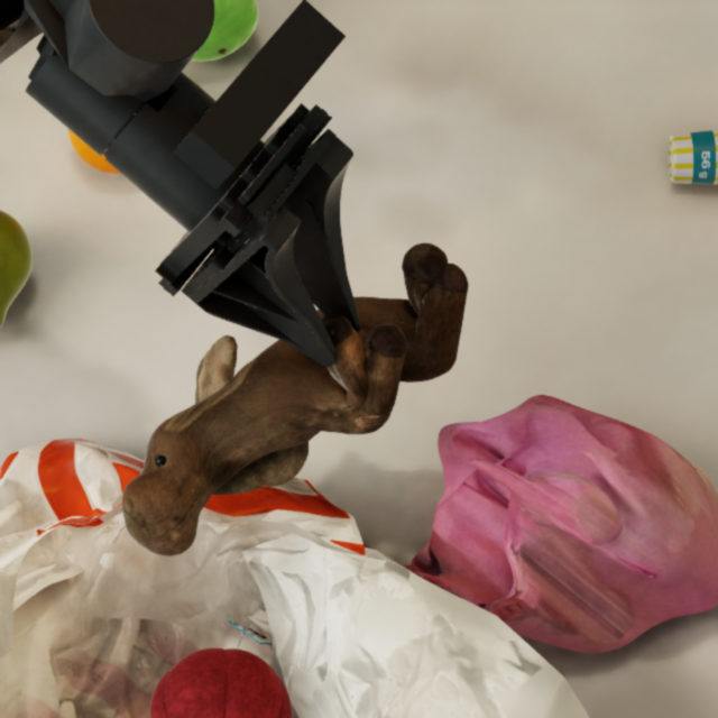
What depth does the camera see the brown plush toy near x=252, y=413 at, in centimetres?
Approximately 91.4cm.
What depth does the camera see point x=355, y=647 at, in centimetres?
Approximately 96.0cm.
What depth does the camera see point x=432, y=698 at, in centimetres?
Approximately 91.4cm.
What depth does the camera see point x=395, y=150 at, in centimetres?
Approximately 124.9cm.
